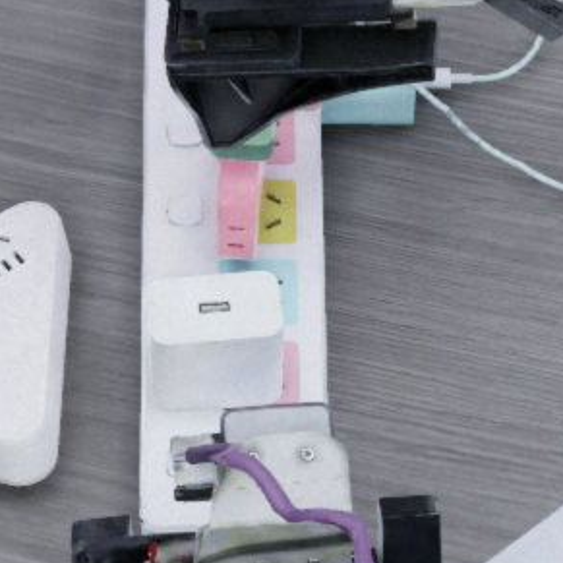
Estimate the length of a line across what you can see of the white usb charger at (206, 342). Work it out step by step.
Actual span ≈ 5.4 cm
Edge pixels: (149, 347), (282, 336)
Span in the image = √((282 - 149)² + (347 - 336)²) = 133 px
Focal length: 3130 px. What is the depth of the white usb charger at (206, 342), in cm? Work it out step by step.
Distance from the camera = focal length × actual span / span in the image = 3130 × 5.4 / 133 = 127.1 cm
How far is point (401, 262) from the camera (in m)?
1.390
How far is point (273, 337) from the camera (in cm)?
126.8
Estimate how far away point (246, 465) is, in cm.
105.8
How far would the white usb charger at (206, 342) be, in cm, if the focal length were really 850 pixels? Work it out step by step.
Distance from the camera = focal length × actual span / span in the image = 850 × 5.4 / 133 = 34.5 cm
